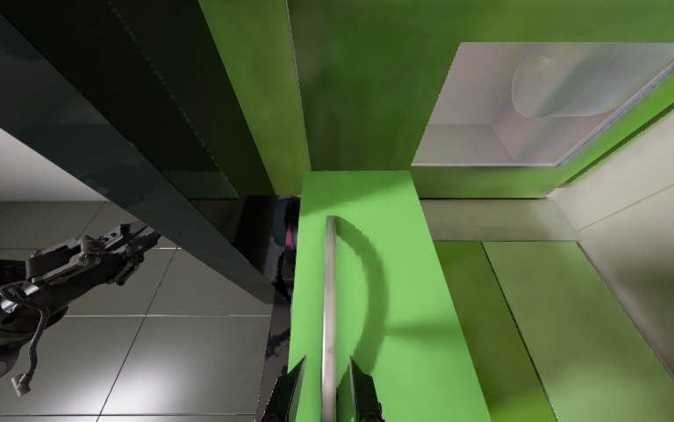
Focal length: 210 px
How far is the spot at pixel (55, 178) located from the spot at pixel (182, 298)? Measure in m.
A straight line from the spot at pixel (55, 178) to the spot at pixel (182, 298) would be 0.931 m long.
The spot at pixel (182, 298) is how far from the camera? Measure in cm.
The z-distance from the camera to the spot at pixel (182, 298) is 89.7 cm.
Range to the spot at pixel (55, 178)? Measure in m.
The spot at pixel (55, 178) appears at a camera distance of 1.032 m.
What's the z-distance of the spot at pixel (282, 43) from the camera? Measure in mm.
From the lens, the spot at pixel (282, 43) is about 293 mm away.
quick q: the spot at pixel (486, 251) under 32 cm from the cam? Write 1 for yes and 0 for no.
0
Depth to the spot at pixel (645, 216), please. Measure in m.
From where the picture was taken, the spot at pixel (645, 216) is about 0.424 m away.
